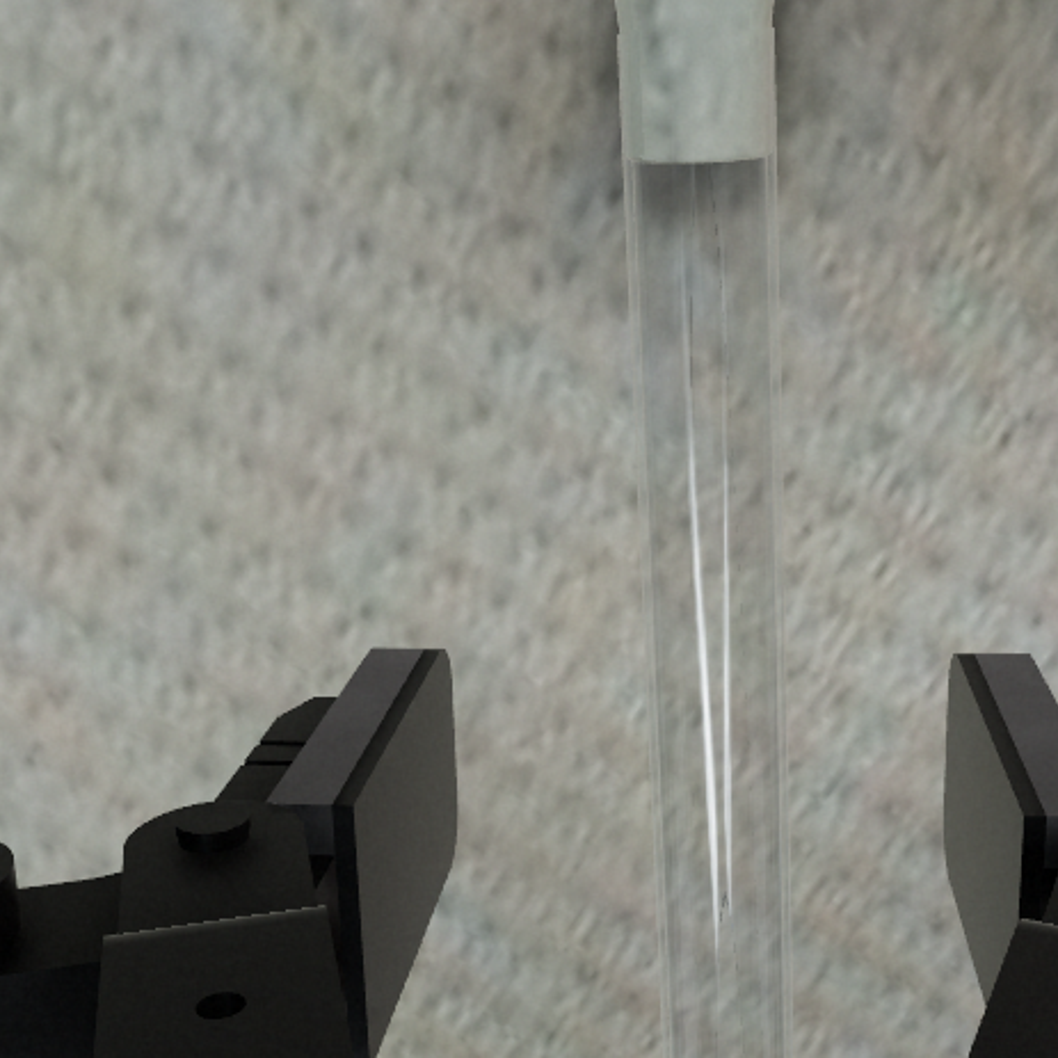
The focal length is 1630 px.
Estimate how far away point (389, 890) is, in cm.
13.0
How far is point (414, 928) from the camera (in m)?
0.139
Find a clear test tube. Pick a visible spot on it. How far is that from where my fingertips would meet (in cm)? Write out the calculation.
Where the fingertips would meet: pixel (696, 765), depth: about 15.1 cm
Clear test tube: pixel (691, 247), depth: about 19.1 cm
Ahead = object depth - fingertip depth = 19.1 - 15.1 = 4.0 cm
Right of the fingertips: about 0.1 cm
Down from the fingertips: about -5.4 cm
Total distance = sqrt(ahead^2 + right^2 + down^2) = sqrt(4.0^2 + 0.1^2 + (-5.4)^2) = 6.7 cm
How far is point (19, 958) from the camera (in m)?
0.106
